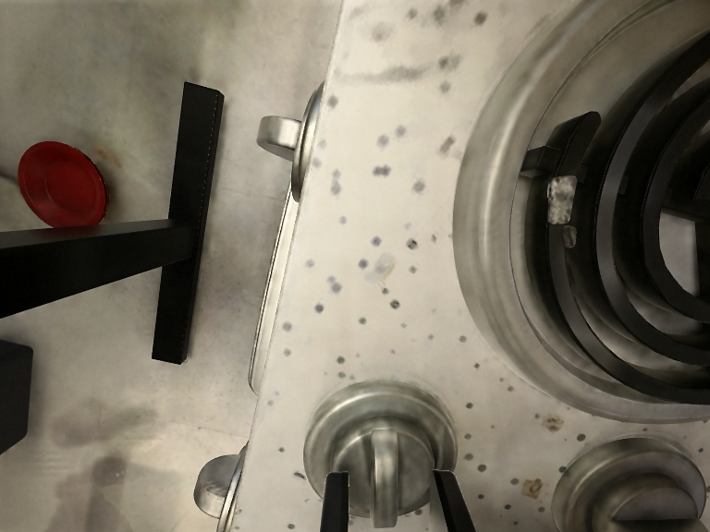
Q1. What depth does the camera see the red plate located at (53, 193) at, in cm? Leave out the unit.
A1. 61.1

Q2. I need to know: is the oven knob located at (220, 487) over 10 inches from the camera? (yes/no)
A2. no

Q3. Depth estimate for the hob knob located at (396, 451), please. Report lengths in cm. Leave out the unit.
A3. 8.6

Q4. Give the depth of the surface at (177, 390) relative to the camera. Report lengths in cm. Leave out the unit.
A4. 73.0

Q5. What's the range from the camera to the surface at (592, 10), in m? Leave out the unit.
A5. 0.068

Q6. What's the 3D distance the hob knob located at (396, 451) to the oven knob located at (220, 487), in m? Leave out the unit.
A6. 0.129

